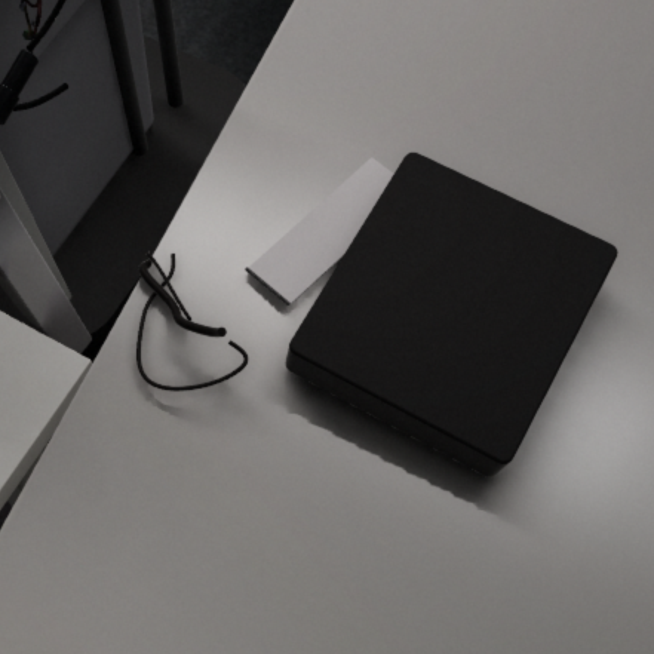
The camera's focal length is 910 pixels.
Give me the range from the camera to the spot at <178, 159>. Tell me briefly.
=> About 147.8 cm from the camera.
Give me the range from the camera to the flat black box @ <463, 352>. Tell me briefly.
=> About 68.9 cm from the camera.
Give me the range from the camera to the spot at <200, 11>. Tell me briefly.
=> About 188.7 cm from the camera.
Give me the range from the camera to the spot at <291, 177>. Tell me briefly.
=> About 79.6 cm from the camera.
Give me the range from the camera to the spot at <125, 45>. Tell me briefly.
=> About 126.5 cm from the camera.
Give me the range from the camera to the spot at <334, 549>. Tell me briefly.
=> About 64.9 cm from the camera.
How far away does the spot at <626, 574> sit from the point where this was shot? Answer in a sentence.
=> That's 66.6 cm.
